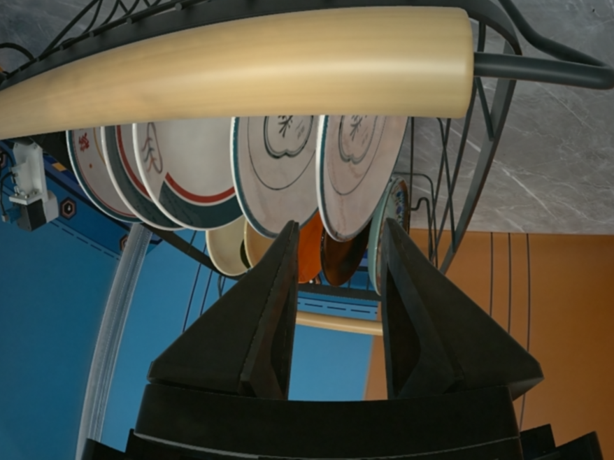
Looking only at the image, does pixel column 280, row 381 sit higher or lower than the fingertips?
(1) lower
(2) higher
1

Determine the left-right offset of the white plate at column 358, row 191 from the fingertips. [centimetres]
1.7 cm right

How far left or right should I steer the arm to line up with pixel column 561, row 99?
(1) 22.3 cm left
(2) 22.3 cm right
2

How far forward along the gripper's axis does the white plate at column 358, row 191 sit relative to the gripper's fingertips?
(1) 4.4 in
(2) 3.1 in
1

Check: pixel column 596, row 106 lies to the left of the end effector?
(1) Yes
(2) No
2

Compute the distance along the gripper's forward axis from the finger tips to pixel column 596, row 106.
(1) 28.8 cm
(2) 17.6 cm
2

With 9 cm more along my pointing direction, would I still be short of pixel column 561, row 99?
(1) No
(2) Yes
2

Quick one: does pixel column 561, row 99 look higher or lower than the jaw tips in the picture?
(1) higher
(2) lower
1

